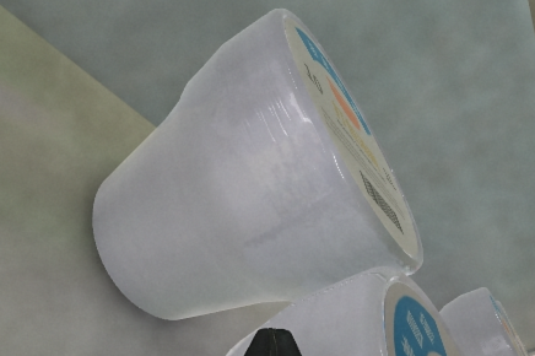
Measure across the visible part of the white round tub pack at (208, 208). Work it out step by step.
Actual size: about 15.8 cm
Edges: (101, 262), (371, 127)
Size in the image = sqrt((371 - 101)^2 + (262 - 127)^2) = 302 px
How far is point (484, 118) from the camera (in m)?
0.402
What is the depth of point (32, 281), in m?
0.188
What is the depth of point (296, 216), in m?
0.165
